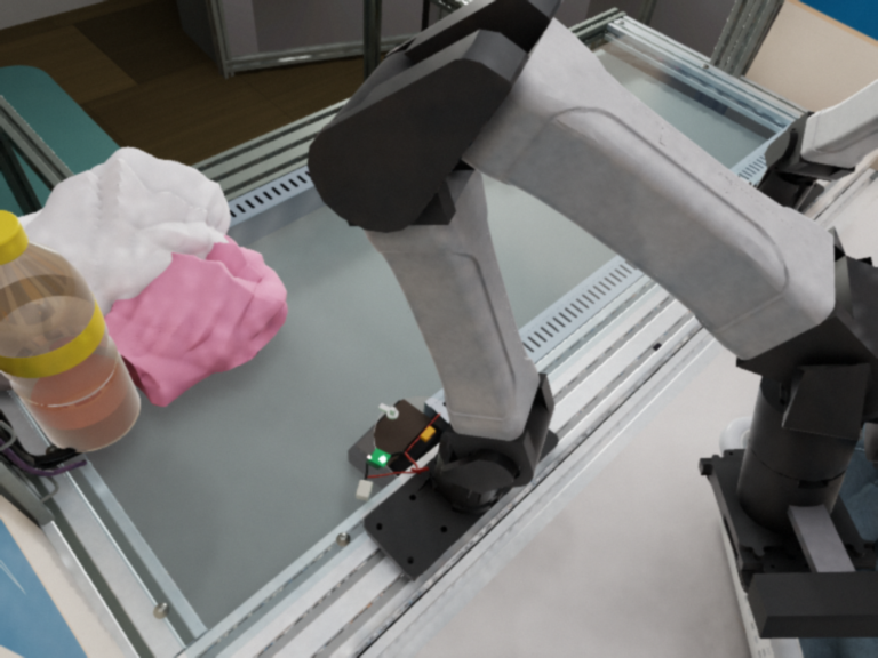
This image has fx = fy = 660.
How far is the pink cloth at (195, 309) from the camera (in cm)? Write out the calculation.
Physical span ≈ 12.1 cm
Edge pixels: (170, 263), (228, 370)
Apparent span = √((228 − 170)² + (370 − 263)²) = 122 px
Distance = focal length × physical span / apparent span = 660 × 12.1 / 122 = 65.5 cm
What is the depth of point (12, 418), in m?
0.63
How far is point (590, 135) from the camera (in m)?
0.28
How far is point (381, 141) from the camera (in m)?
0.30
